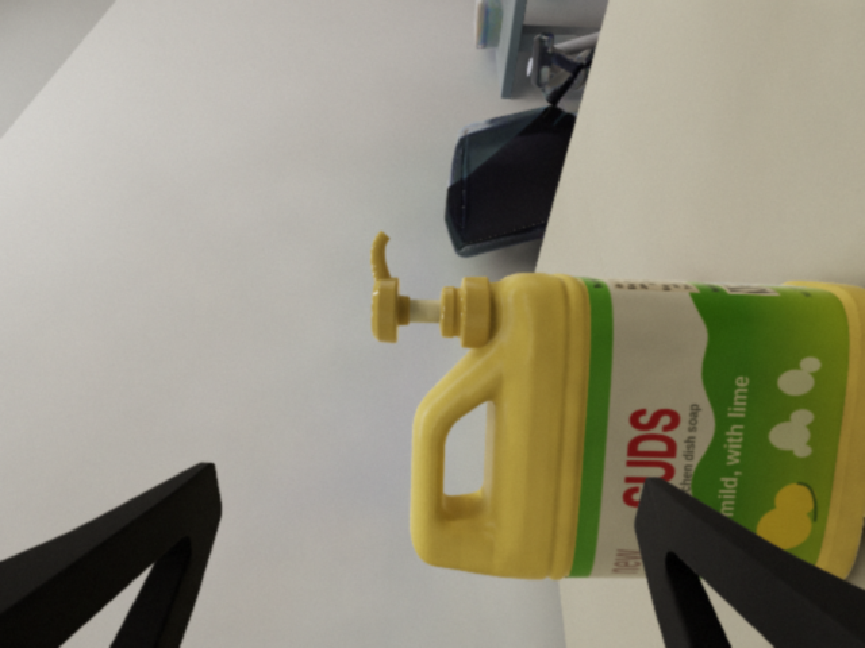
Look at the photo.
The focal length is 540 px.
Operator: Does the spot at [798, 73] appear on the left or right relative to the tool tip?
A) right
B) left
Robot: A
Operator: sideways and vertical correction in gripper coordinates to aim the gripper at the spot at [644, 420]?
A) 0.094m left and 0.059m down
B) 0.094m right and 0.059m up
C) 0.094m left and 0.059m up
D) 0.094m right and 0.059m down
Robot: D
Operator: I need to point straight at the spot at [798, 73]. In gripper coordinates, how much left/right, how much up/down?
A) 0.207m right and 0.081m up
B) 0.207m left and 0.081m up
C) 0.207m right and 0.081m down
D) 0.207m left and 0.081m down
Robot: A
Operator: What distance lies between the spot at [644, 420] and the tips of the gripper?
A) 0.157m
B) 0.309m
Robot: A
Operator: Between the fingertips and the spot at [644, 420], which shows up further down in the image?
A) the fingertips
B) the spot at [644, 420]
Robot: A
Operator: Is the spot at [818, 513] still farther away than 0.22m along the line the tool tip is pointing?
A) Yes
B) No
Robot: B
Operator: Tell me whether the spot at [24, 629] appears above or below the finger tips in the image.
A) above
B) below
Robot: B
